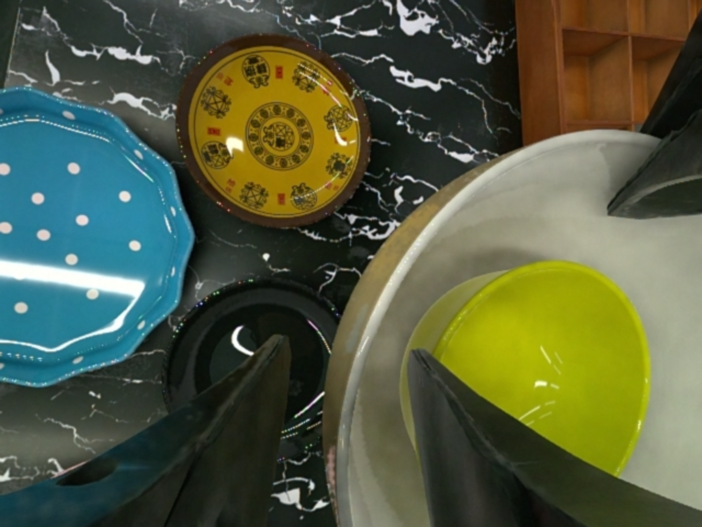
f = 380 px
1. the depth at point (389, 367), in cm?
18.6 centimeters
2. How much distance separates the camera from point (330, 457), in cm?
10.2 centimeters
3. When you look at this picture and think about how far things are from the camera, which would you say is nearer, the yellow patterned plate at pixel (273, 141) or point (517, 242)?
point (517, 242)
